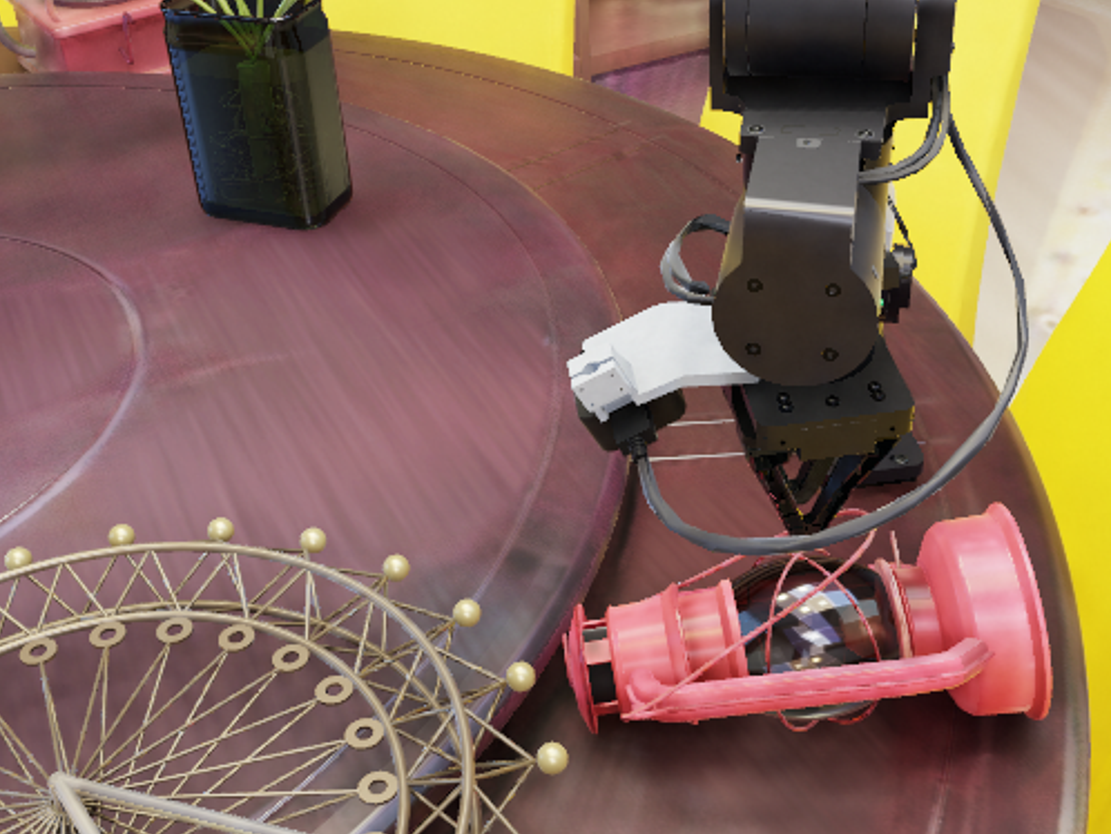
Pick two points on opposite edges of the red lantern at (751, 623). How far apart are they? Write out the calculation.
True size ≈ 23.7 cm
Edge pixels: (564, 633), (1041, 610)
Apparent size = √((1041 - 564)² + (633 - 610)²) = 478 px
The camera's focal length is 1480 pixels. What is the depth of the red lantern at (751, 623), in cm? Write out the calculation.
Depth = focal length · true size / apparent size = 1480 · 23.7 / 478 = 73.4 cm
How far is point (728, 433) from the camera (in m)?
1.007
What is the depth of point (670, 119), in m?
1.439
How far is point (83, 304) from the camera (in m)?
1.088
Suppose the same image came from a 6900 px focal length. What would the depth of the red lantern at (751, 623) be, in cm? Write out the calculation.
Depth = focal length · true size / apparent size = 6900 · 23.7 / 478 = 342.1 cm
